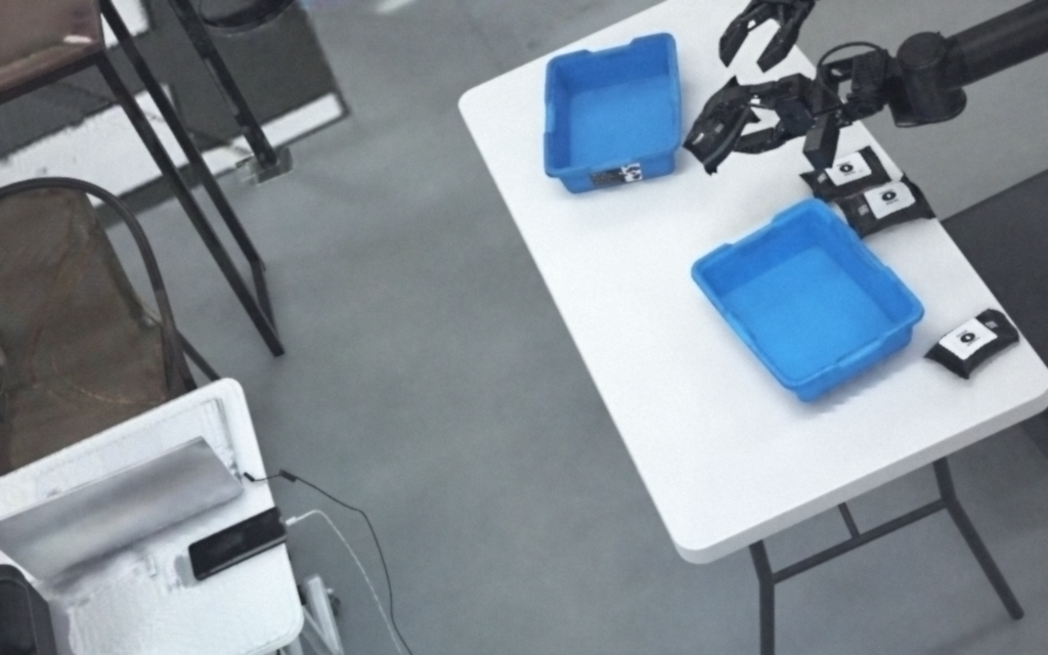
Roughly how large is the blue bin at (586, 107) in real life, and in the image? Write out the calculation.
Actual size ≈ 24.3 cm
Edge pixels: (544, 127), (681, 101)
Size in pixels = √((681 - 544)² + (127 - 101)²) = 139 px
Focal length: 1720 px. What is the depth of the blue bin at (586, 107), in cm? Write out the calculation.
Distance from the camera = focal length × actual size / size in pixels = 1720 × 24.3 / 139 = 300.7 cm
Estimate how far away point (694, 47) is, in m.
3.135
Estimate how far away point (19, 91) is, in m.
3.407
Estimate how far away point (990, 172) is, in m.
3.776
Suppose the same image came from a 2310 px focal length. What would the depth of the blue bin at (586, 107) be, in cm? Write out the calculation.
Distance from the camera = focal length × actual size / size in pixels = 2310 × 24.3 / 139 = 403.8 cm
